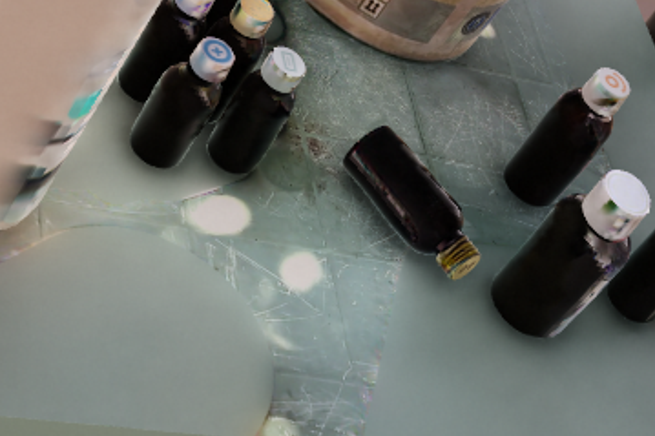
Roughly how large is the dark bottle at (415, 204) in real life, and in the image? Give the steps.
Actual size ≈ 9.9 cm
Opposite edges: (359, 139), (448, 243)
Size in pixels = √((448 − 359)² + (243 − 139)²) = 137 px
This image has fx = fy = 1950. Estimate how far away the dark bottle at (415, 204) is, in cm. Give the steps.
Depth = focal length × actual size ÷ size in pixels = 1950 × 9.9 ÷ 137 = 140.9 cm
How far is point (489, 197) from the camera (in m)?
1.50
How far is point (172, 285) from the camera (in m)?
1.29
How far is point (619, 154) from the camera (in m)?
1.61
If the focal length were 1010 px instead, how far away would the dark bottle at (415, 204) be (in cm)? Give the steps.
Depth = focal length × actual size ÷ size in pixels = 1010 × 9.9 ÷ 137 = 73.0 cm
